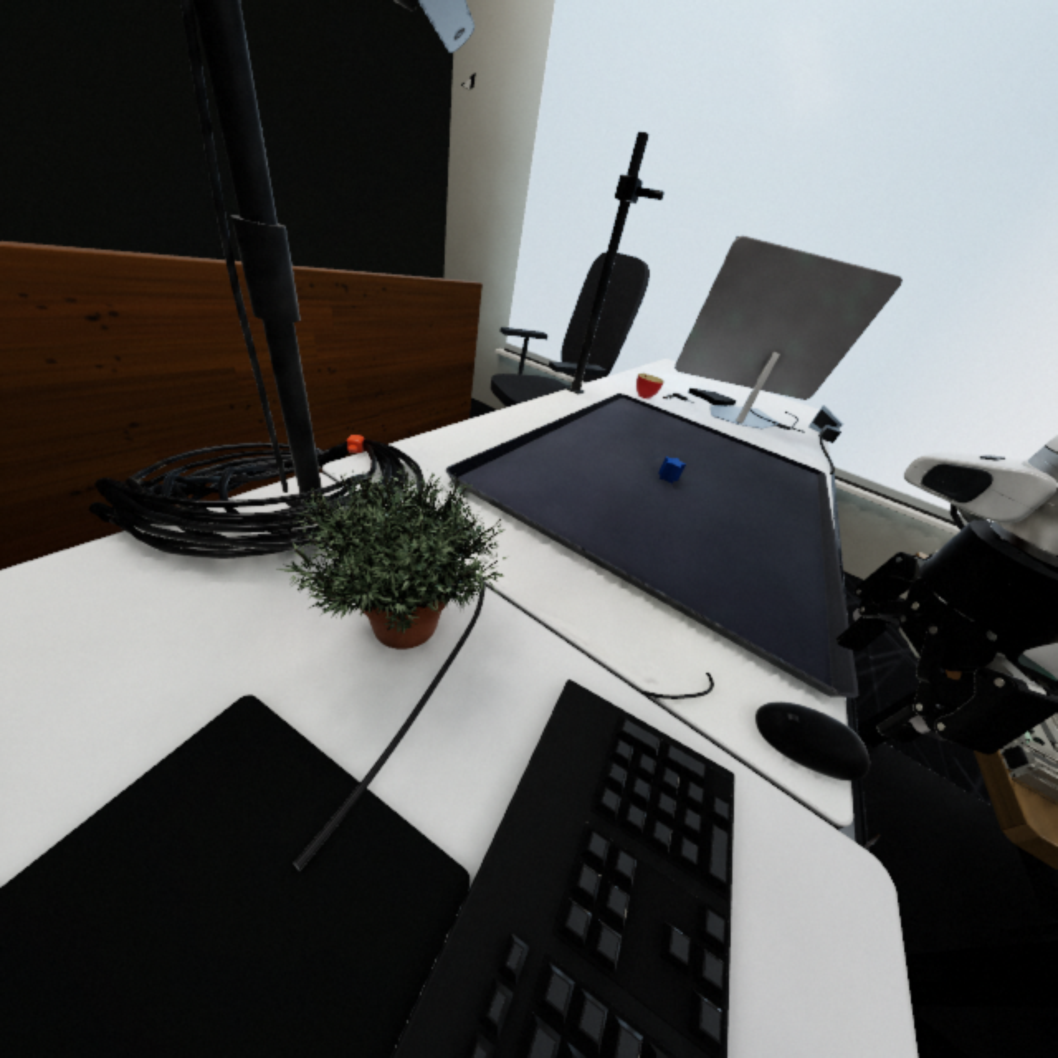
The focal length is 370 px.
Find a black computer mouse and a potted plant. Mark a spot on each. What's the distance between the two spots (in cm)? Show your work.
Black computer mouse: at (812, 744), depth ≈ 34.0 cm
Potted plant: at (420, 549), depth ≈ 27.3 cm
Gap in the image plane ≈ 38.7 cm
Depth gap = 34.0 - 27.3 = 6.7 cm
Straight-line distance = sqrt(gap in the image plane^2 + depth gap^2) = sqrt(38.7^2 + 6.7^2) = 39.3 cm
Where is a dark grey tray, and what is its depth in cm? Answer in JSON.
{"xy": [600, 493], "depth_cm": 67.3}
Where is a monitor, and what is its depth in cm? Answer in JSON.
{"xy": [781, 319], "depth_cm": 107.9}
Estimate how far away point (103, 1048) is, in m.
0.168
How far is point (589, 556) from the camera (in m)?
0.509
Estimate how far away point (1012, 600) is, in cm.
22.8
